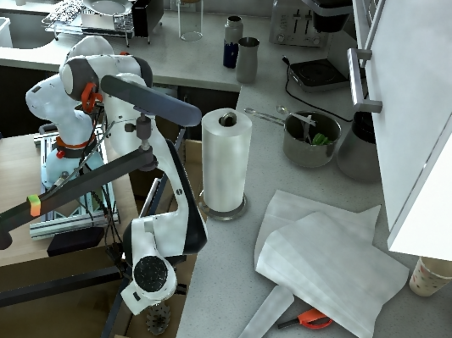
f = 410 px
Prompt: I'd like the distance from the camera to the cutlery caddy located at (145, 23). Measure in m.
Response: About 1.79 meters

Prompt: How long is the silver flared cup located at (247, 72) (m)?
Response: About 0.18 meters

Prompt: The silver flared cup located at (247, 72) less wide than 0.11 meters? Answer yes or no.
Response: Yes

